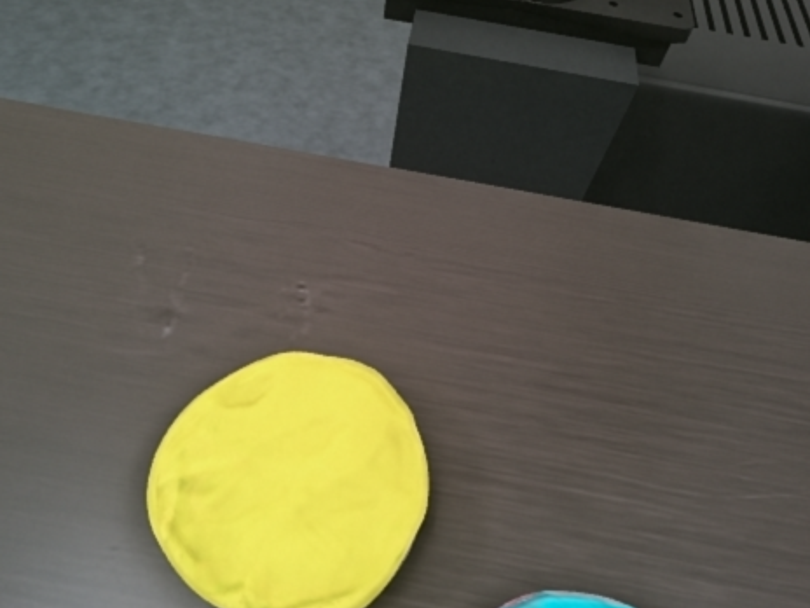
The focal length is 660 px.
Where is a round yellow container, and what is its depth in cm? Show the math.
Location: (266, 535)
Edge pixels: (148, 486), (427, 486)
Span in pixels = 427 − 148 = 279 px
True span ≈ 9.0 cm
Distance = focal length × true span / span in pixels = 660 × 9.0 / 279 = 21.3 cm
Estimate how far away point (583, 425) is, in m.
0.26
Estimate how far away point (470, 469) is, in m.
0.24
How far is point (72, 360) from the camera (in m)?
0.25
